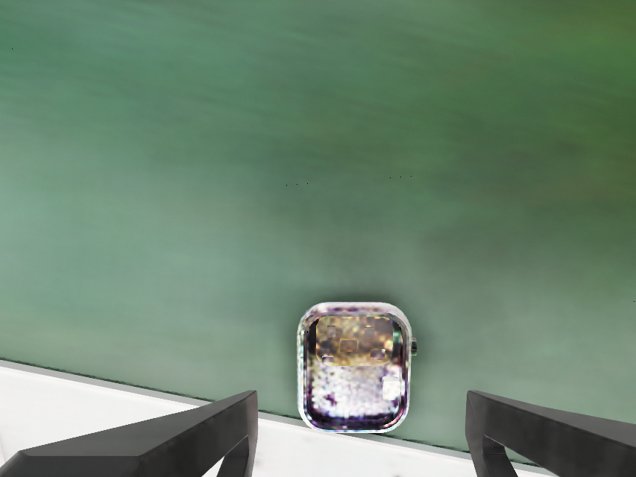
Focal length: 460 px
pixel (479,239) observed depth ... 157 mm
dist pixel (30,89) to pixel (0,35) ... 19 mm
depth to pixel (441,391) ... 167 mm
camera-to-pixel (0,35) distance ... 150 mm
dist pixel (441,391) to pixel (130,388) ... 113 mm
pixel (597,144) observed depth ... 151 mm
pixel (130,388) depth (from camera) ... 167 mm
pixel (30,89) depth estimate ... 152 mm
